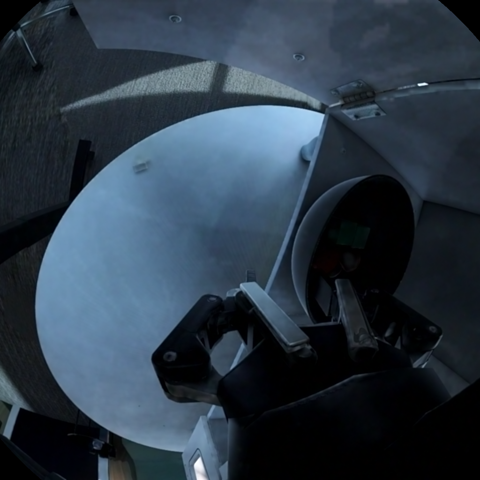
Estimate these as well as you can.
Prompt: Determine the left-right offset of the green block at column 338, row 227 from the fingertips. (in cm)
Response: For the green block at column 338, row 227: 6.5 centimeters to the right.

Prompt: My fingers need to get to the surface at column 324, row 170. Left or right, up or down, forward or back, by how much each (cm)?
Response: Move 5.4 centimeters to the right, 8.6 centimeters up and 7.0 centimeters forward.

Prompt: Would you say the surface at column 471, row 279 is less than 50 centimeters from the gripper's fingertips? (yes/no)
Response: yes

Prompt: Tell me whether the hand should shift up or down, as the wrist camera sees it, to point at the green block at column 338, row 227.
Response: Move the hand up.

Prompt: What 3D move, in the hand's own frame, puts the fingertips on the surface at column 367, row 143 (cm)?
Response: It's 12.4 centimeters to the right, 12.8 centimeters up and 9.2 centimeters forward.

Prompt: Report the distance the green block at column 338, row 227 lies ahead of the fingertips along the gripper's heading. (in cm)
Response: Looks like 4.7 centimeters.

